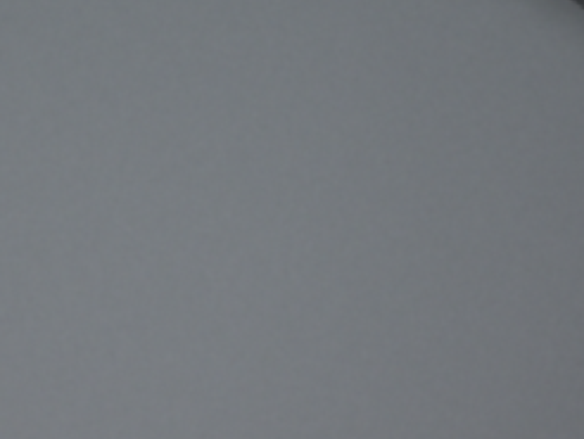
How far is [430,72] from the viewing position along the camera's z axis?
0.863m

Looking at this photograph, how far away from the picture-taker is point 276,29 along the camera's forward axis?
0.847m

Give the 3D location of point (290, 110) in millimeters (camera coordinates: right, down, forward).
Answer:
(0, -20, 844)

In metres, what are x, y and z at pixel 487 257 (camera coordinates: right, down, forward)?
(0.036, 0.007, 0.859)

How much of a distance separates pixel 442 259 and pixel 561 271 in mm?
26

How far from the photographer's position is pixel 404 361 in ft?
2.765

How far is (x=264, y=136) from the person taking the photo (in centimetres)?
83.9

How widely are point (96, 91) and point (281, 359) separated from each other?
0.191ft

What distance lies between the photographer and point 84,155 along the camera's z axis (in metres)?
0.818

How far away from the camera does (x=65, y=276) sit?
31.88 inches

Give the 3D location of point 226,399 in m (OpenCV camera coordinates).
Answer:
(-0.012, 0.032, 0.821)

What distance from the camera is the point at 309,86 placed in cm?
84.7

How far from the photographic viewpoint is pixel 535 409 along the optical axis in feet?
2.806

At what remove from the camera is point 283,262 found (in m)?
0.835
